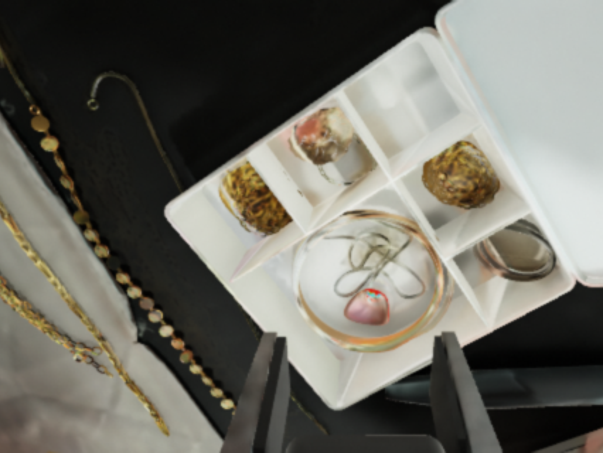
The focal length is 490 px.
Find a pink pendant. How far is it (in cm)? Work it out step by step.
Pixel: (367, 305)
Edge pixels: (335, 282), (405, 264)
Apparent size = sqrt((405 - 335)**2 + (282 - 264)**2) = 72 px
Real size ~ 3.2 cm
Depth = focal length * real size / apparent size = 490 * 3.2 / 72 = 21.8 cm
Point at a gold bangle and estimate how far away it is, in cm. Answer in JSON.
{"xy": [382, 347], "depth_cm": 21.8}
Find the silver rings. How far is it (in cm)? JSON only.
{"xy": [530, 254], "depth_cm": 19.9}
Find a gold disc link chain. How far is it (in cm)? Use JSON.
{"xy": [92, 234], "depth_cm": 20.8}
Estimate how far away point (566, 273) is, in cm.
18.8
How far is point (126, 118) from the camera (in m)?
0.19
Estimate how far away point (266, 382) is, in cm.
13.3
